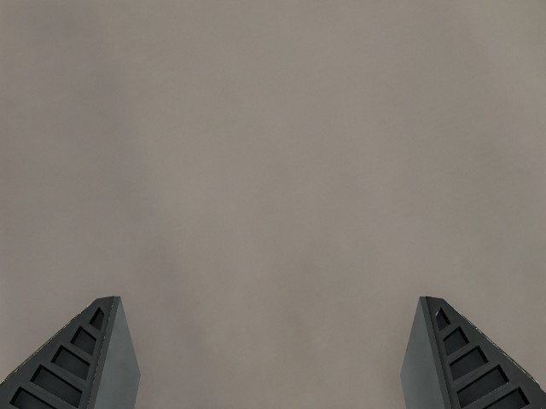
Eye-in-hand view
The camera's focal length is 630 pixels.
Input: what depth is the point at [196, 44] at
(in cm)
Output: approx. 21.4 cm
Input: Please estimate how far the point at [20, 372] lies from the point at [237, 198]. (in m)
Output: approx. 0.107 m
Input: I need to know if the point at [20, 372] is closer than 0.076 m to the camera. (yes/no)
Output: no
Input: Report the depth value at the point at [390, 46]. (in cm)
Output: approx. 21.2 cm
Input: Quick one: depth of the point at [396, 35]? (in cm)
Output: approx. 21.2 cm
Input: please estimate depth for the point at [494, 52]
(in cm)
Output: approx. 21.0 cm
